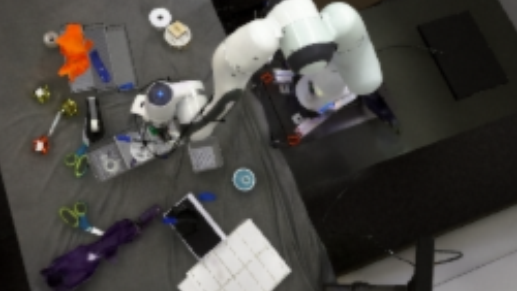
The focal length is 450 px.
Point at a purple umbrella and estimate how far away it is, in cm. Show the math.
Location: (77, 267)
Opposite edges: (47, 285), (160, 210)
Apparent span = sqrt((160 - 47)**2 + (285 - 210)**2) = 136 px
Actual span ~ 40.5 cm
Distance from the camera = focal length * actual span / apparent span = 450 * 40.5 / 136 = 134.0 cm
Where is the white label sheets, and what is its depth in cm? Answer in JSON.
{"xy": [236, 256], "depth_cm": 148.8}
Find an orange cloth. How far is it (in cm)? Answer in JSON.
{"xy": [69, 46], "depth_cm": 152.4}
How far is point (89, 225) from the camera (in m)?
1.47
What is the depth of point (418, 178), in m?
2.41
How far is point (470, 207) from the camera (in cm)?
238.7
